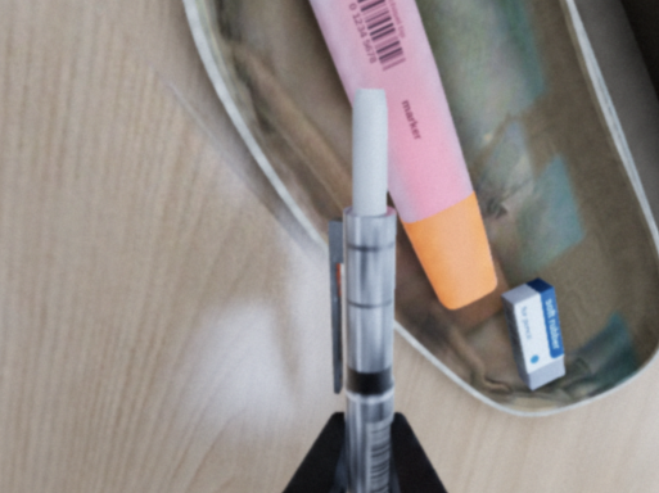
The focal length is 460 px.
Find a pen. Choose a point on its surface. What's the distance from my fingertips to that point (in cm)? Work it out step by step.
Where the fingertips would meet: at (368, 433), depth ≈ 10.7 cm
Pen: at (369, 451), depth ≈ 9.6 cm
Ahead = object depth - fingertip depth = 9.6 - 10.7 = -1.1 cm
Right of the fingertips ≈ 0.1 cm
Down from the fingertips ≈ 0.0 cm
Distance = √(ahead² + right² + down²) = √((-1.1)² + 0.1² + 0.0²) = 1.1 cm
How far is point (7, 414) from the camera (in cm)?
13.7
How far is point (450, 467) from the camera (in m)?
0.210
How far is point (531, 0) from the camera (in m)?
0.136
